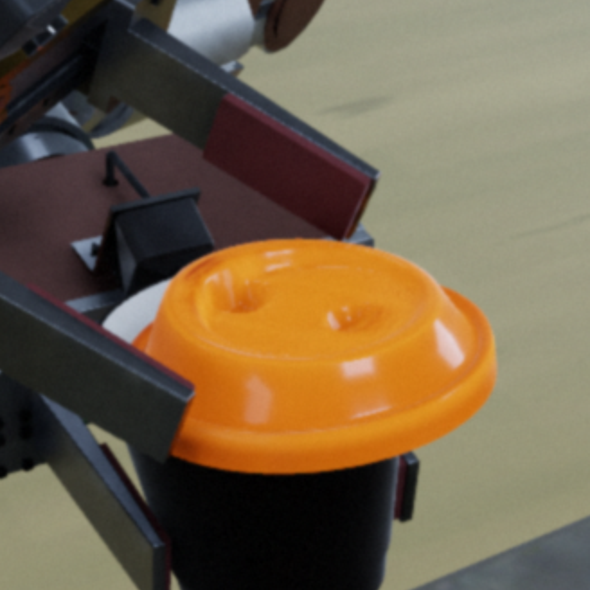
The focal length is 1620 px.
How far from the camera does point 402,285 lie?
39.4 centimetres

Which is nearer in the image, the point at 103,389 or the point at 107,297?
the point at 103,389

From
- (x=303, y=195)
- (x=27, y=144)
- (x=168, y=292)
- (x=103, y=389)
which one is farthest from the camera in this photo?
(x=27, y=144)

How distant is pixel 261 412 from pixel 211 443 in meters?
0.01

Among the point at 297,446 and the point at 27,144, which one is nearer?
the point at 297,446

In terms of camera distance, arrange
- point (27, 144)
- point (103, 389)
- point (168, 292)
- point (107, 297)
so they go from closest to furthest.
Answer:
point (103, 389), point (168, 292), point (107, 297), point (27, 144)

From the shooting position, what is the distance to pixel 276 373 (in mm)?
357

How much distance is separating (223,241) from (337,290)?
11.8 cm

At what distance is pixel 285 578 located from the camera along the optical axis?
16.17 inches

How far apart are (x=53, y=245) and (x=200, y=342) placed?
146 millimetres

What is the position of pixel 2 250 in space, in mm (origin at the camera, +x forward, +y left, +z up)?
(495, 88, 13)

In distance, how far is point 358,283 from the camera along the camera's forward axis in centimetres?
39.7

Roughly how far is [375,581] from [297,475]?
0.06 metres

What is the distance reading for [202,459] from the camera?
0.36m

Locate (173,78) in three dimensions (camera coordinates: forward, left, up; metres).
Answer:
(0.416, 0.031, 0.055)

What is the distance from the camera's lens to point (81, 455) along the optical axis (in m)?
0.44

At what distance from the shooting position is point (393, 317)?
1.240 feet

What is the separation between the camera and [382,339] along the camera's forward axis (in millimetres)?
368

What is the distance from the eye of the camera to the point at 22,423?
1.532ft

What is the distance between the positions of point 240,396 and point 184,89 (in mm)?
96

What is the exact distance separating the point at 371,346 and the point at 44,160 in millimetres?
210

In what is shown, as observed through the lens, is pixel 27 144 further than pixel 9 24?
Yes

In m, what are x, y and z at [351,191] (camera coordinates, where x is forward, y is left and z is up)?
(0.406, -0.014, 0.026)
